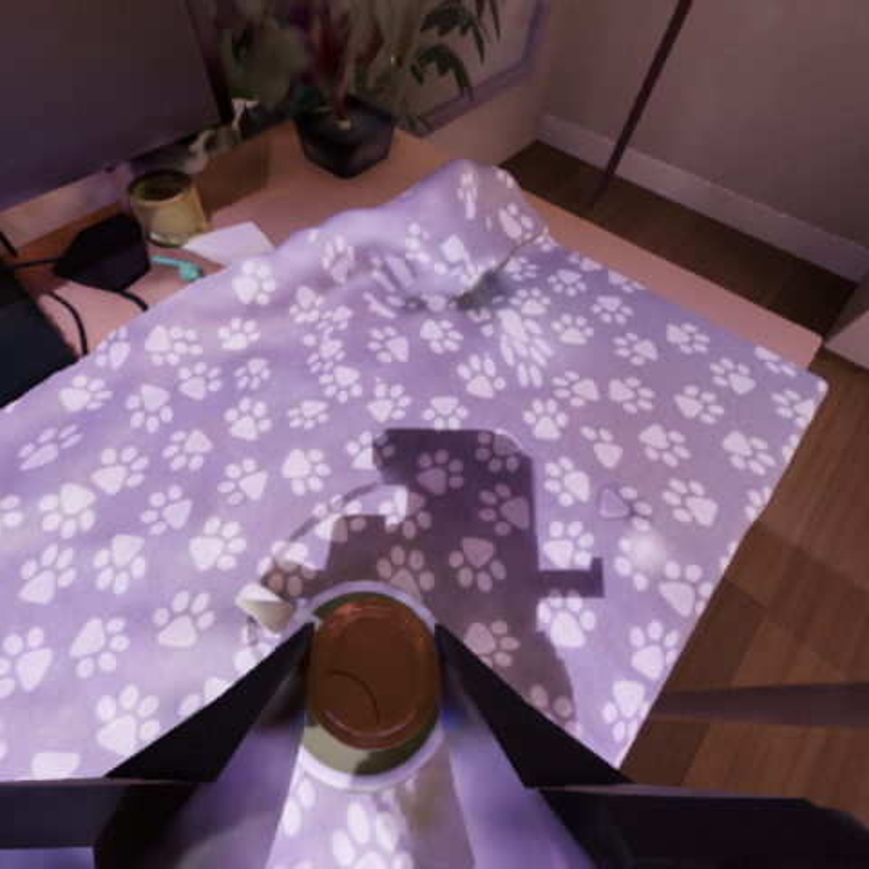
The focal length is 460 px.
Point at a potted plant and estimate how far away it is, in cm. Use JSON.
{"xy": [359, 124], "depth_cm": 52.5}
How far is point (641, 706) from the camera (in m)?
0.256
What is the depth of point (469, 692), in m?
0.089
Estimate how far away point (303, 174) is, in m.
0.528
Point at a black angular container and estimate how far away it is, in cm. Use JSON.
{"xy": [122, 239], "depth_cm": 45.3}
